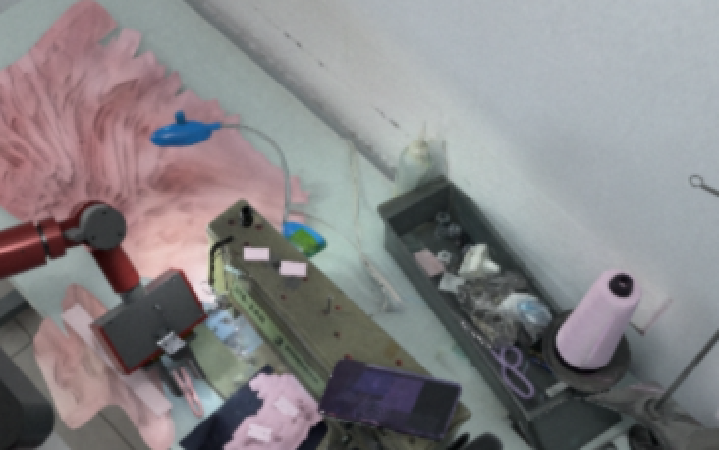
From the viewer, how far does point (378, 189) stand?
74.90 inches

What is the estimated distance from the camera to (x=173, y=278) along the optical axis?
161.9 centimetres

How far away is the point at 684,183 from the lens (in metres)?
1.459

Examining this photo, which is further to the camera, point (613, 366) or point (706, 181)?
point (613, 366)

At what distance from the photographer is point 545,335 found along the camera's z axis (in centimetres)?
167.2

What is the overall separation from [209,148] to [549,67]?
0.615 meters

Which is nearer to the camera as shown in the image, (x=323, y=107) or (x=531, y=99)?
(x=531, y=99)

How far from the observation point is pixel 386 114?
6.119 feet

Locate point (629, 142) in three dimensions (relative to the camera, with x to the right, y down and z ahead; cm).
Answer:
(33.9, -10.3, 148.6)

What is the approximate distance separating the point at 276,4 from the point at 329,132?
0.755ft

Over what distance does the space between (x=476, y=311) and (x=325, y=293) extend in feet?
1.151

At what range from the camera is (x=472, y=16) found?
61.58 inches

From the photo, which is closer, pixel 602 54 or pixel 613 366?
pixel 602 54

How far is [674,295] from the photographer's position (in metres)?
1.602

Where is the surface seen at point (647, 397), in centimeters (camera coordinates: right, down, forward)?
(40.2, 24.3, 164.1)

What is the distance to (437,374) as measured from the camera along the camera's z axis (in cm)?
173.8

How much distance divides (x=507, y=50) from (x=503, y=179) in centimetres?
24.5
